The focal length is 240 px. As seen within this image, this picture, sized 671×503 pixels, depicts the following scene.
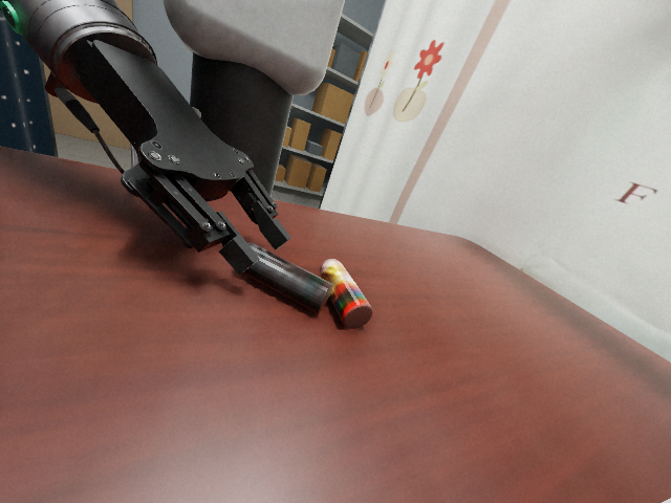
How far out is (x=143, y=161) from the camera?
0.122 meters

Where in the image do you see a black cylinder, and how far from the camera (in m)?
[308, 297], 0.158 m

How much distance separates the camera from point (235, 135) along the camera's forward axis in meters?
0.310

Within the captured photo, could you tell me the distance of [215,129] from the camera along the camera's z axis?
1.002 ft

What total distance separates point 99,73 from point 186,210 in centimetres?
9.7

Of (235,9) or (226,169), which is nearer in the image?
(226,169)

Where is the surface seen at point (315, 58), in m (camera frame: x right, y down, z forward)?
(-0.024, -0.230, 0.288)

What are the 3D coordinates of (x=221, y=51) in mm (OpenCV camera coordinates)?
(-124, -217, 263)

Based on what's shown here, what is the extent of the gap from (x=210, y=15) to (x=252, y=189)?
0.199m

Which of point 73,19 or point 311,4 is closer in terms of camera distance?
point 73,19

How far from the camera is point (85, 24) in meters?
0.131

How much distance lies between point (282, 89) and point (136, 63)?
19.5 cm

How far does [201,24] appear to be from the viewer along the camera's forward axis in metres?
0.240

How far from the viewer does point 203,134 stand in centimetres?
16.7

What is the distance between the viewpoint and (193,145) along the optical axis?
0.152 metres

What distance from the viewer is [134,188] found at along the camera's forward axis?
0.421ft

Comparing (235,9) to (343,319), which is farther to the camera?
(235,9)

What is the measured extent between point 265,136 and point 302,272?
24.8 cm
